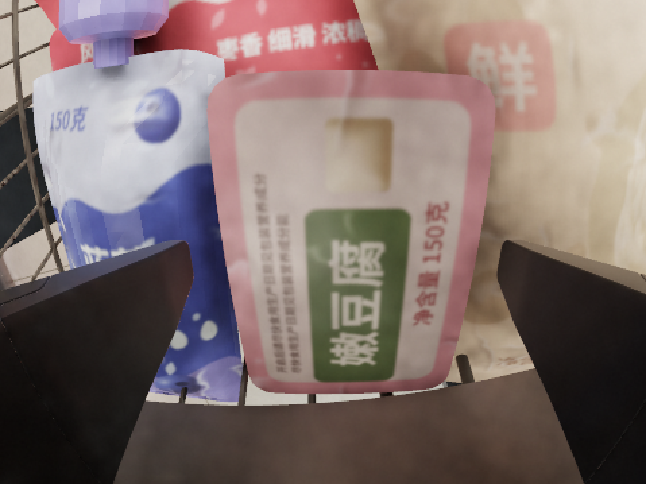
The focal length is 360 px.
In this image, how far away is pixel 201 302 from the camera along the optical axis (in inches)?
4.18

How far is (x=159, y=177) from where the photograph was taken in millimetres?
83

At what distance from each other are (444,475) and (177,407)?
3.39 inches

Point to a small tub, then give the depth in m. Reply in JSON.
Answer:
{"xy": [403, 154], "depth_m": 0.071}

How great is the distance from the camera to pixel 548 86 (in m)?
0.064

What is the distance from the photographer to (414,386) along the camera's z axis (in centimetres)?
10.3

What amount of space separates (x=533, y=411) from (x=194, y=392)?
0.121m

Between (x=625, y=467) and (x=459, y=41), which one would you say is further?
(x=459, y=41)

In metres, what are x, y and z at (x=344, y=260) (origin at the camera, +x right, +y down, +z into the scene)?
(0.005, 0.004, 0.083)

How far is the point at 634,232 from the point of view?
0.254ft

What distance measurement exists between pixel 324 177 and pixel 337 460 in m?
0.077

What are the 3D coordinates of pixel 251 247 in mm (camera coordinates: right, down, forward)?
(-17, 1, 82)

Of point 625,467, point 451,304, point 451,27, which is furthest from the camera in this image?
point 451,304

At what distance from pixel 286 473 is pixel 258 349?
0.124 ft

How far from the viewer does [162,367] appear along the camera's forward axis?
11.0 centimetres

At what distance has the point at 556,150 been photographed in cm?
7.0

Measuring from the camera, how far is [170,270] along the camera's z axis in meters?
0.070

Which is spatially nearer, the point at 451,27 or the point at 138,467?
the point at 451,27
